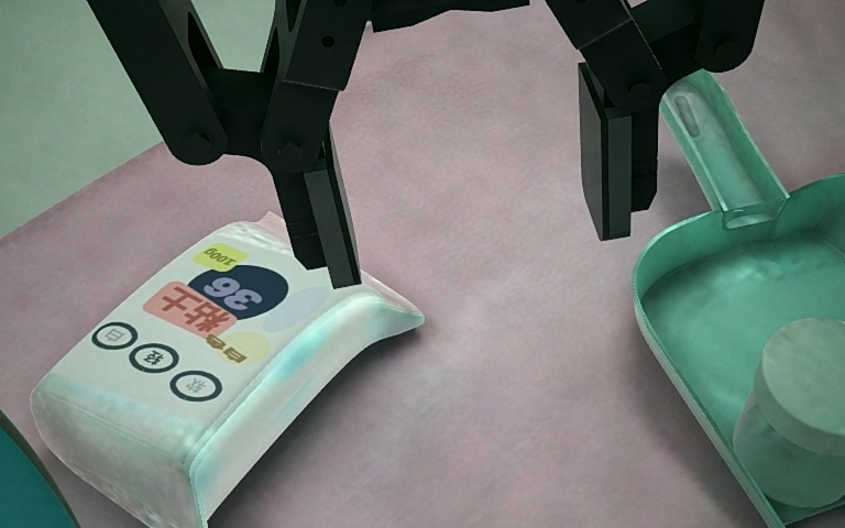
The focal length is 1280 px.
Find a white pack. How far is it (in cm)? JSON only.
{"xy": [178, 337], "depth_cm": 44.7}
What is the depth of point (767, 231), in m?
0.54
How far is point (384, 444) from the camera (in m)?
0.47
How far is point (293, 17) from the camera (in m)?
0.25
